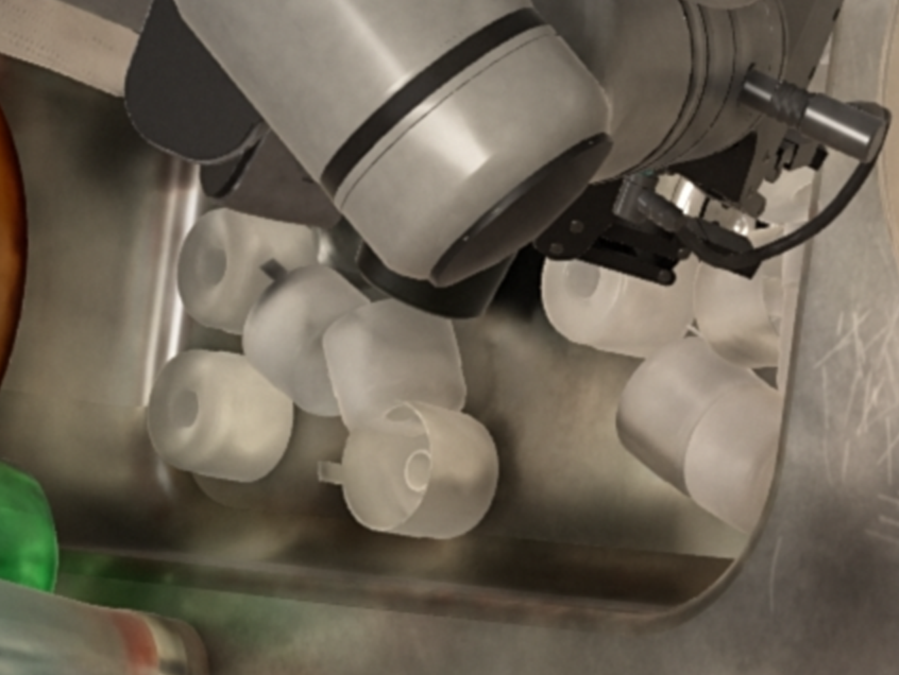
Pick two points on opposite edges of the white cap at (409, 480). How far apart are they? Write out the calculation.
True size ≈ 6.2 cm
Opposite edges: (363, 525), (474, 419)
Apparent size = √((474 - 363)² + (525 - 419)²) = 153 px
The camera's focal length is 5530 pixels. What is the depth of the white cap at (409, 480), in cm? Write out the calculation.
Distance = focal length · true size / apparent size = 5530 · 6.2 / 153 = 224.1 cm
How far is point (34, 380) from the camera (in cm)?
235.9
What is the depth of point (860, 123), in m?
1.253
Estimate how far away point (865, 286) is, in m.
1.964
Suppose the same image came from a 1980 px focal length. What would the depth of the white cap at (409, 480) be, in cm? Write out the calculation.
Distance = focal length · true size / apparent size = 1980 · 6.2 / 153 = 80.2 cm
